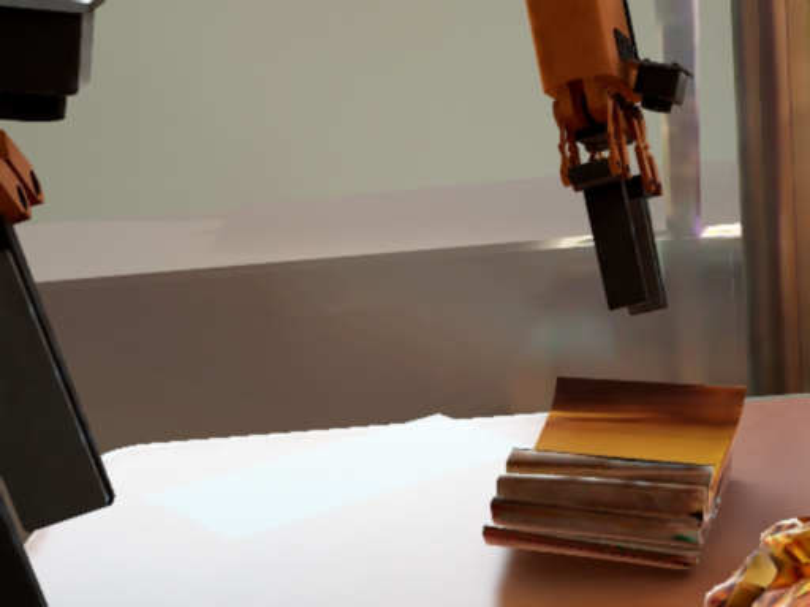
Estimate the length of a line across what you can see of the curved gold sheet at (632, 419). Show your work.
Real size ≈ 10.3 cm
Edges: (554, 401), (730, 442)
Size in pixels = √((730 − 554)² + (442 − 401)²) = 181 px
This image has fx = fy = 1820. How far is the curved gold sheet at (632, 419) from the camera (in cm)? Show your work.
Distance from the camera = focal length × real size ÷ size in pixels = 1820 × 10.3 ÷ 181 = 103.6 cm
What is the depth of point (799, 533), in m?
0.727
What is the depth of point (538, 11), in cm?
99.5
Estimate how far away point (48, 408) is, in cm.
40.8
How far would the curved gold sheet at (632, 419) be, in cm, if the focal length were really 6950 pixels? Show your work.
Distance from the camera = focal length × real size ÷ size in pixels = 6950 × 10.3 ÷ 181 = 395.5 cm
